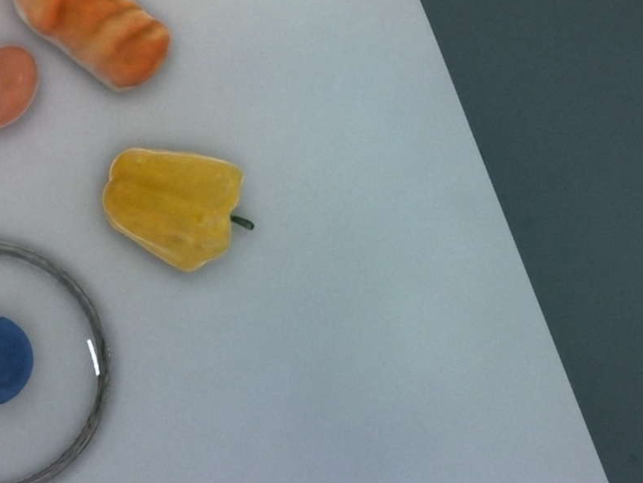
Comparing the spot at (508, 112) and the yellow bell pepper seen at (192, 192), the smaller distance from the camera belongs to the yellow bell pepper seen at (192, 192).
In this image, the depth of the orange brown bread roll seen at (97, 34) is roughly 1.27 metres.
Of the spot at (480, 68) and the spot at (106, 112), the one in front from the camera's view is the spot at (106, 112).
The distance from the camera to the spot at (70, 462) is 1.24 metres.
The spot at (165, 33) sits 1.28 metres from the camera.
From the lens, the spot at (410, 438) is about 1.31 metres away.
